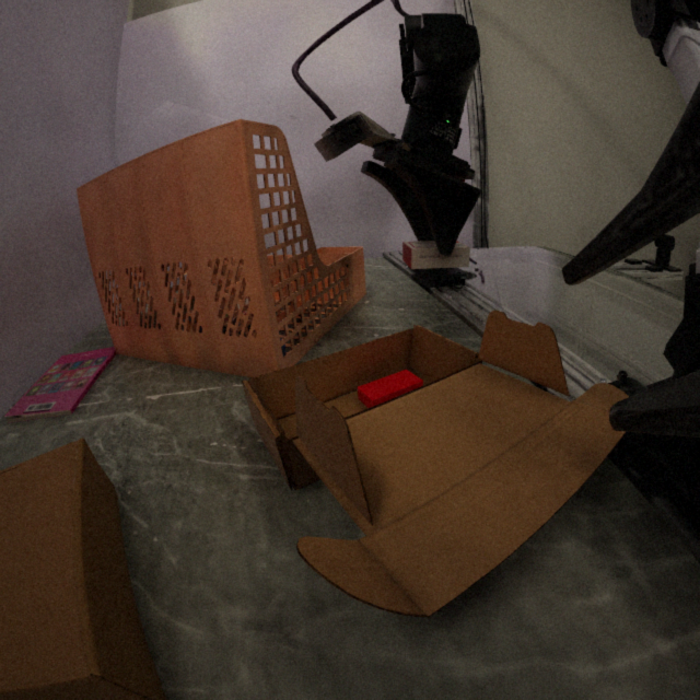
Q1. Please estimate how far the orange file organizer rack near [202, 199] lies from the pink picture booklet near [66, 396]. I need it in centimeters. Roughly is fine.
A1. 32

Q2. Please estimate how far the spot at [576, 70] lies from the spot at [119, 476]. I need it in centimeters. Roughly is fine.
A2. 171

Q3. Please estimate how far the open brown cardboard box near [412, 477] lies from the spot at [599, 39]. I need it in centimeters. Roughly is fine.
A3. 178

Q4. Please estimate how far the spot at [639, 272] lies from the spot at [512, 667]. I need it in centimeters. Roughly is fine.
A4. 104

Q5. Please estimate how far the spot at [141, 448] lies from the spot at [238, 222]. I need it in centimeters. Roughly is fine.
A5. 24

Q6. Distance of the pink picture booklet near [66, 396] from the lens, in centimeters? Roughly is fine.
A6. 37

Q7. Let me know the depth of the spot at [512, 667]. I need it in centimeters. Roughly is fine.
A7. 11

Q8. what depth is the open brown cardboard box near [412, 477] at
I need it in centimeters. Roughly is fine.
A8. 17

